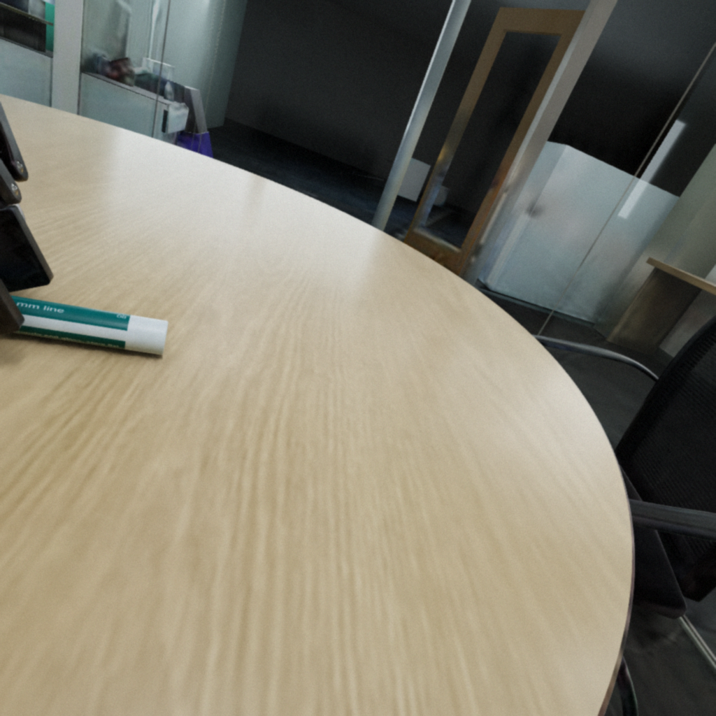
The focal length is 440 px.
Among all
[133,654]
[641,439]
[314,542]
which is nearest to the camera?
[133,654]

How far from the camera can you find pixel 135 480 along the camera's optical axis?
0.164 metres

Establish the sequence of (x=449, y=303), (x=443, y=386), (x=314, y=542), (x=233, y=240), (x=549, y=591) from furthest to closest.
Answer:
1. (x=449, y=303)
2. (x=233, y=240)
3. (x=443, y=386)
4. (x=549, y=591)
5. (x=314, y=542)

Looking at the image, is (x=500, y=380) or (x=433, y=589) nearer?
(x=433, y=589)

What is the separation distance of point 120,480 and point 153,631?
0.189ft

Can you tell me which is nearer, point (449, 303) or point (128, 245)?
point (128, 245)

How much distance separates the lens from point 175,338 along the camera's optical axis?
25.4 cm

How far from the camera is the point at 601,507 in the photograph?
258mm

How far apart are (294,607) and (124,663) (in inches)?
1.95

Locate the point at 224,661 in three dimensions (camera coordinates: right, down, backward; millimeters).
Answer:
(-38, 85, -124)

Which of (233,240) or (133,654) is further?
(233,240)

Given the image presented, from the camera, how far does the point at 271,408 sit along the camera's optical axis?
22.9cm

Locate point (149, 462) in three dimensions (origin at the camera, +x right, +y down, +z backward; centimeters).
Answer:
(-8.2, 4.1, -17.3)

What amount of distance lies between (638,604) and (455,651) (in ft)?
2.163

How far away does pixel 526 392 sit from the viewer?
36.8 cm

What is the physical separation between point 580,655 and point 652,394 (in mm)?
941

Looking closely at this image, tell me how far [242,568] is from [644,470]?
985 millimetres

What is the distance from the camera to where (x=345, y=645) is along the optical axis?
0.139 metres

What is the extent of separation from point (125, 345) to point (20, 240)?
0.066 metres

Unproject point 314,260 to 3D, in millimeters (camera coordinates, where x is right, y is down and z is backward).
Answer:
(-47, -105, -476)

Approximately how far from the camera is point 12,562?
0.126 metres

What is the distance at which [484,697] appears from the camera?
140 millimetres

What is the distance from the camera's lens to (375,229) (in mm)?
749
